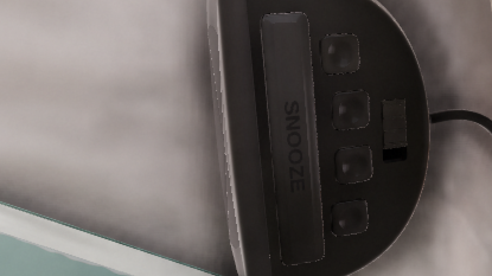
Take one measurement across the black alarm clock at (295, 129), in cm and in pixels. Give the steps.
Real size: about 6.4 cm
Endpoints: (216, 137), (429, 118)
Size in pixels = sqrt((429 - 216)^2 + (137 - 118)^2) = 214 px
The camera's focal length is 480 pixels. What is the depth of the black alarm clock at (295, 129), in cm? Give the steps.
Depth = focal length * real size / size in pixels = 480 * 6.4 / 214 = 14.4 cm
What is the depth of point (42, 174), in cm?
16.1
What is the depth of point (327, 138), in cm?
13.3
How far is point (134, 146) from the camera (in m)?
0.166
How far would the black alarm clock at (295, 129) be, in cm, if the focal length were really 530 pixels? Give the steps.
Depth = focal length * real size / size in pixels = 530 * 6.4 / 214 = 15.9 cm
